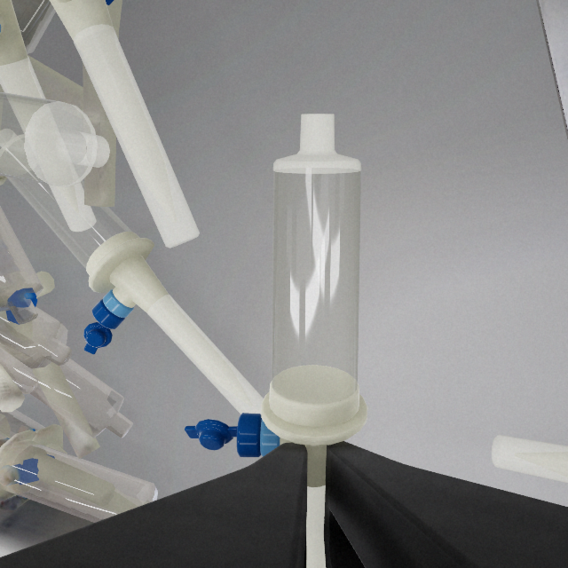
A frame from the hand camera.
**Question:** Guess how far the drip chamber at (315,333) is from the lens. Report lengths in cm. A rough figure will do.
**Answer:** 8 cm

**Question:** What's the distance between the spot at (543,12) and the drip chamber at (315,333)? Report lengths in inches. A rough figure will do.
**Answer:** 2 in

